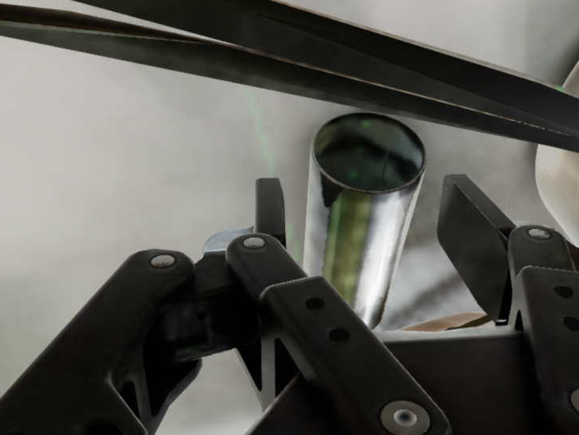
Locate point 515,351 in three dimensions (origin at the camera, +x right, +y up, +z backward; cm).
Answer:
(3.7, -2.2, -9.3)

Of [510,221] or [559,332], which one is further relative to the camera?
[510,221]

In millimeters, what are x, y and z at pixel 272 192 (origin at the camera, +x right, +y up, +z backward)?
(-4, 6, -150)

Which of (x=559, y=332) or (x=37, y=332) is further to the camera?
(x=37, y=332)

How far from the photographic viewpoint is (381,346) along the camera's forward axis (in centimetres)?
8.4

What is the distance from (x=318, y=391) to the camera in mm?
81

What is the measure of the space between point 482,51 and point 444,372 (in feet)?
0.368

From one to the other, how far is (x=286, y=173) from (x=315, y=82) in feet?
0.450

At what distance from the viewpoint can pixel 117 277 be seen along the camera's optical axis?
0.357 feet

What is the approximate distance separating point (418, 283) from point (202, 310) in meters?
0.172

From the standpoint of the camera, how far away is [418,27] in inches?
6.02

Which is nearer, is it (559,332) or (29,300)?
(559,332)

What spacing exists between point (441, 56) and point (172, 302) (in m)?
0.086

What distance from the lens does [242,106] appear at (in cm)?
15.4

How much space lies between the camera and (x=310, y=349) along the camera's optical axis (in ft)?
0.275

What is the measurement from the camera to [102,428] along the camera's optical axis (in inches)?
3.06

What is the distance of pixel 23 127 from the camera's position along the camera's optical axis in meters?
0.137
